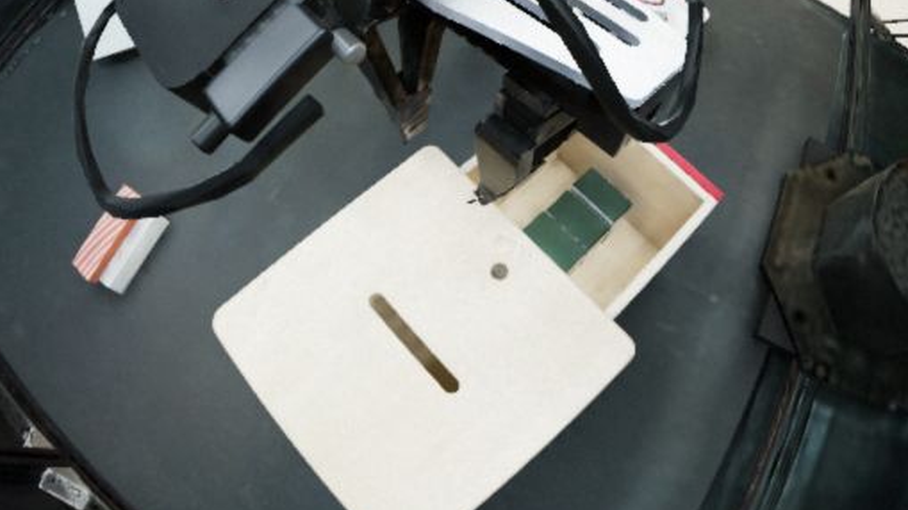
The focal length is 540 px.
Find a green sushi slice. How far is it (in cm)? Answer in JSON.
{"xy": [568, 213], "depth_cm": 33.1}
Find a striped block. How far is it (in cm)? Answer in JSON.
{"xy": [91, 270], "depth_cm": 32.2}
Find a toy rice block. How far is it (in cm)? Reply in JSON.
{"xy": [116, 275], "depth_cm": 33.4}
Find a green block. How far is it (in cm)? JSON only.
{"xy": [616, 205], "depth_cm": 33.2}
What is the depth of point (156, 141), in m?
0.41
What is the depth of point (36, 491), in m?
0.23
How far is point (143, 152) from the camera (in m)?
0.40
